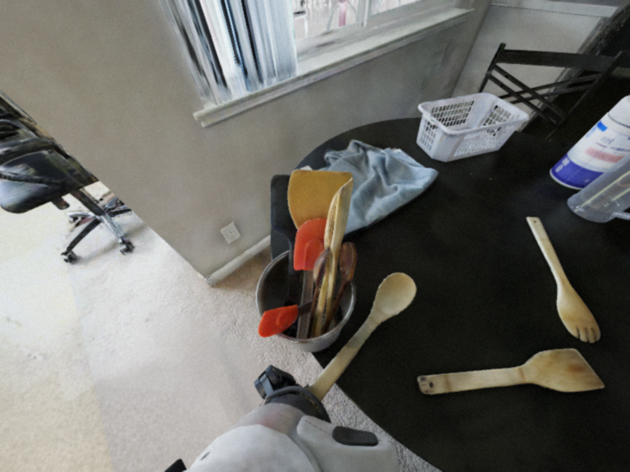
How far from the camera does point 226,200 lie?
1.015m

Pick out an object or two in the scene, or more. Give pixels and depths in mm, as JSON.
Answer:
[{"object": "clear cup", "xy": [607, 192], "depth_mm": 511}, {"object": "office chair", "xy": [27, 171], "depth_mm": 1131}, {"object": "white plastic basket", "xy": [456, 147], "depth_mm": 670}, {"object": "wooden spoon", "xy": [404, 288], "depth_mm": 411}, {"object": "black chair", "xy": [591, 61], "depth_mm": 915}, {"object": "wooden utensil", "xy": [553, 362], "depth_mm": 378}]

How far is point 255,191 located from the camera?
1.100 metres

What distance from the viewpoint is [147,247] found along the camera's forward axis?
1.481 meters

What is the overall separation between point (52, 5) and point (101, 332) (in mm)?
1370

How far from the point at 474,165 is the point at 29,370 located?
2.155 meters

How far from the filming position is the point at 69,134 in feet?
1.844

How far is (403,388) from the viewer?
37.3 cm

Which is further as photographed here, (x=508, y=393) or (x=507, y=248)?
(x=507, y=248)

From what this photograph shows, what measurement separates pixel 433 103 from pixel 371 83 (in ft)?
2.016

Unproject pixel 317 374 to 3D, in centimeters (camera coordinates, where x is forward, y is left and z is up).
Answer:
(102.0, -1.0, -65.1)

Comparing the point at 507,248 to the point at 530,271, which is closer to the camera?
the point at 530,271

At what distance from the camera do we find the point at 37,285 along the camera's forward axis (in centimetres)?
134.5

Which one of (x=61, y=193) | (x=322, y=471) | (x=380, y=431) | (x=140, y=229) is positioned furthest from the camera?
(x=140, y=229)

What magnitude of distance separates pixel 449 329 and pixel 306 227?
1.176 feet

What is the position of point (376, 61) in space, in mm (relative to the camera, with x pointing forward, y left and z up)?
(1118, -314, 899)

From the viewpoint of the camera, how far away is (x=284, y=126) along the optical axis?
38.72 inches

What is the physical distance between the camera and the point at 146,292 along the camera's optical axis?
1.289m
